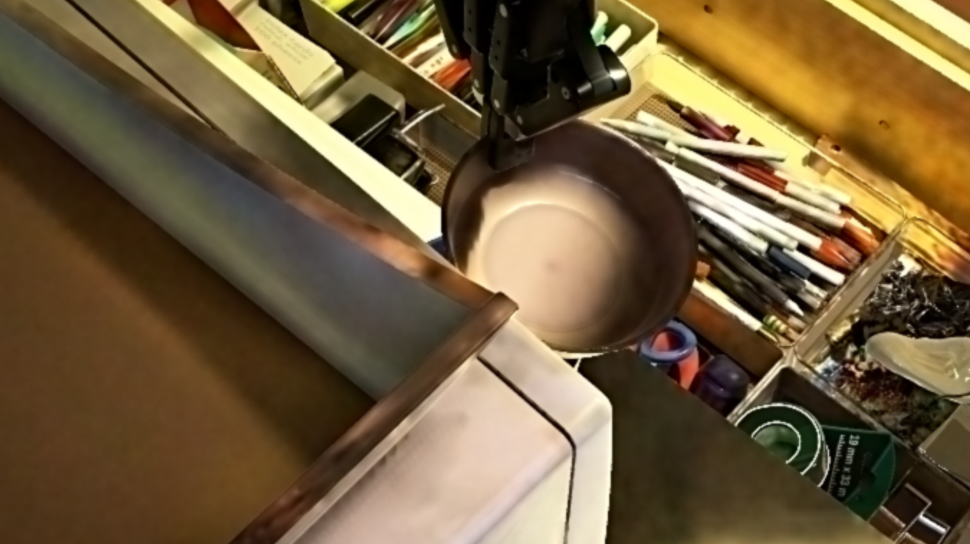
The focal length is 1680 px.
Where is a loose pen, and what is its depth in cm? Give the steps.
Position in the image: (700, 161)
Endpoints: (677, 153), (842, 226)
Size in the image = sqrt((842 - 677)**2 + (226 - 153)**2) = 180 px
Actual size ~ 12.6 cm
Depth = focal length * actual size / size in the image = 1680 * 12.6 / 180 = 117.6 cm
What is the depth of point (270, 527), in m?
0.429
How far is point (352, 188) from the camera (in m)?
0.578
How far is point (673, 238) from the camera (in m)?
0.765
